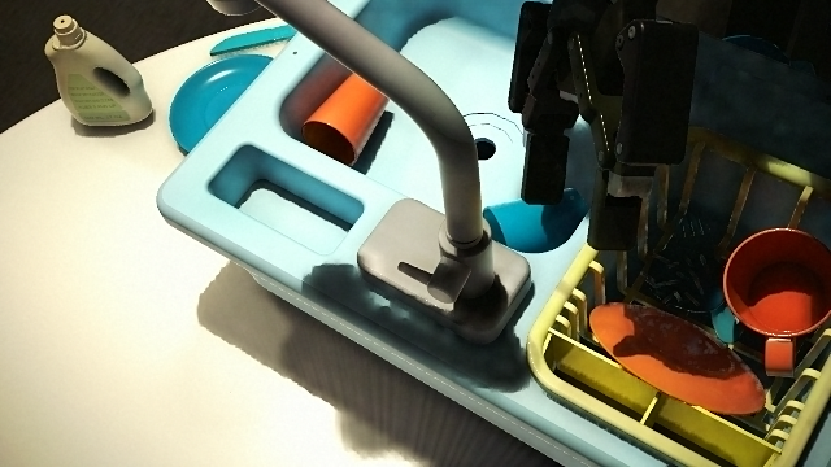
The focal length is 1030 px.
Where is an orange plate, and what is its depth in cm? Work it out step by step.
Pixel: (649, 337)
Endpoints: (589, 314), (765, 402)
Span in the image = sqrt((765 - 589)**2 + (402 - 314)**2) = 197 px
Real span ~ 9.8 cm
Depth = focal length * real span / span in the image = 1030 * 9.8 / 197 = 51.2 cm
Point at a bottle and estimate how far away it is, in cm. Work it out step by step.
Pixel: (95, 62)
Endpoints: (50, 39), (134, 123)
Span in the image = sqrt((134 - 50)**2 + (123 - 39)**2) = 119 px
Real span ~ 8.5 cm
Depth = focal length * real span / span in the image = 1030 * 8.5 / 119 = 73.6 cm
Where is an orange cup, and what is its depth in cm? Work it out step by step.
Pixel: (781, 282)
Endpoints: (777, 228), (777, 375)
Span in the image = 375 - 228 = 147 px
Real span ~ 7.7 cm
Depth = focal length * real span / span in the image = 1030 * 7.7 / 147 = 54.0 cm
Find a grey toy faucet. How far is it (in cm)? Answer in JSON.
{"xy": [482, 301], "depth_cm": 52.4}
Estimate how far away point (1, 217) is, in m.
0.725
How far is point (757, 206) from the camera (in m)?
0.591
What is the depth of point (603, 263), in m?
0.583
